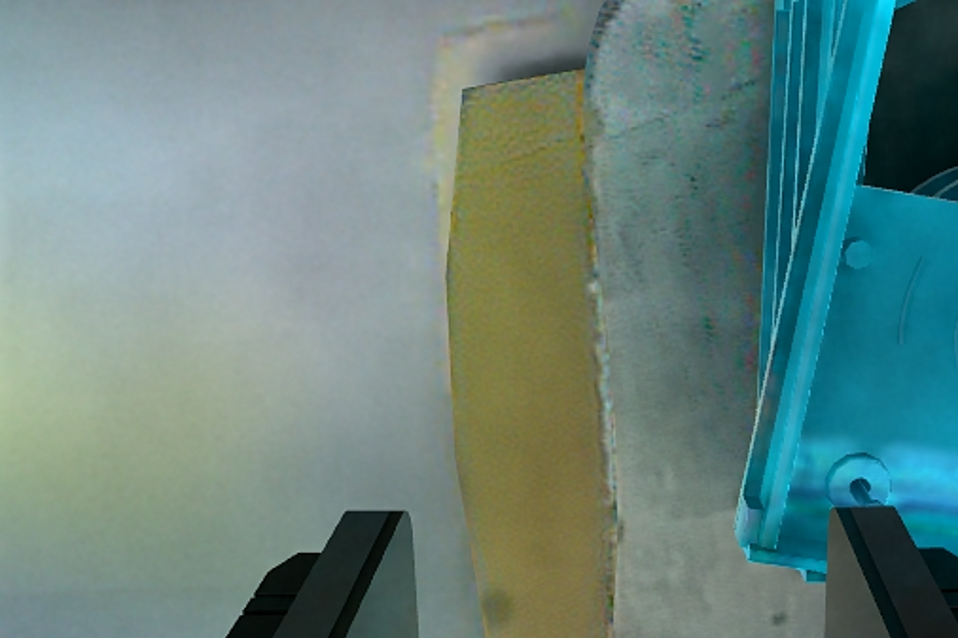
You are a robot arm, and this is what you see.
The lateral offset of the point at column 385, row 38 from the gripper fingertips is 5.3 centimetres left.
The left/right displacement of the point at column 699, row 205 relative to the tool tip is 1.6 centimetres right.
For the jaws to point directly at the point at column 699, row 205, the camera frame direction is up.
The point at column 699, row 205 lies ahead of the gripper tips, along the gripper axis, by 14.3 centimetres.
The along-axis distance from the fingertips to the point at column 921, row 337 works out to 7.3 centimetres.
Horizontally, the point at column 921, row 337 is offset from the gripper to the right.
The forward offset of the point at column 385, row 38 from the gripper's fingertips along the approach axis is 16.5 centimetres.
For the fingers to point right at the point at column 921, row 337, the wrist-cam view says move up.
